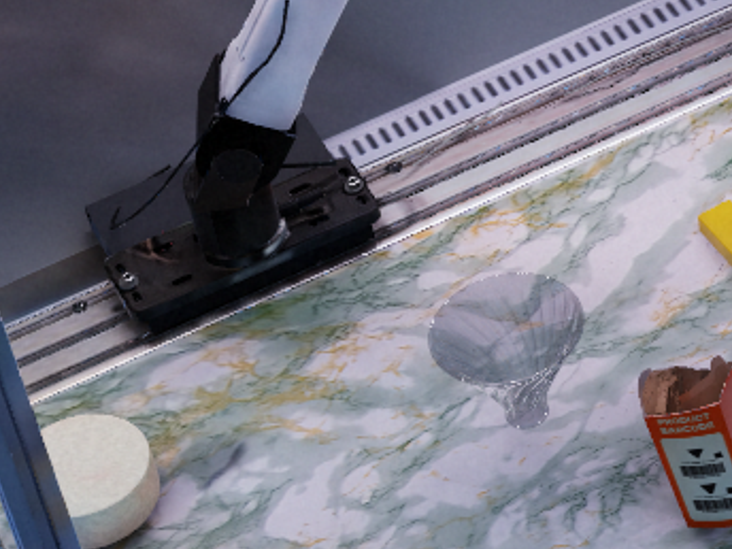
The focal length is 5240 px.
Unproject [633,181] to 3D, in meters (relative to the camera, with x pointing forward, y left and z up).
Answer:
(3.844, -0.196, 0.068)

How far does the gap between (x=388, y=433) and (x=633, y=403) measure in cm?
17.5

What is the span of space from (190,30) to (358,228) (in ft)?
0.996

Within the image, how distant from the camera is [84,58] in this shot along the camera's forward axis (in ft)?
13.335

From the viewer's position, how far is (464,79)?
12.988 feet

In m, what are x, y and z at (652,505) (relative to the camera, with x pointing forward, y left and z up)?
(3.606, -0.197, -0.159)

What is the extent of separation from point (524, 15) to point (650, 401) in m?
0.547

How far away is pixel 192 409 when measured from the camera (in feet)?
12.348

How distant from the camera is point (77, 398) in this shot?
3795 millimetres

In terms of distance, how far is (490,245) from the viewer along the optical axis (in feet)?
12.550

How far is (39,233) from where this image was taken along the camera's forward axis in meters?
3.929

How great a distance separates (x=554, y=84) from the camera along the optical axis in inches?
154.94

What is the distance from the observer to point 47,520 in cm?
284.2
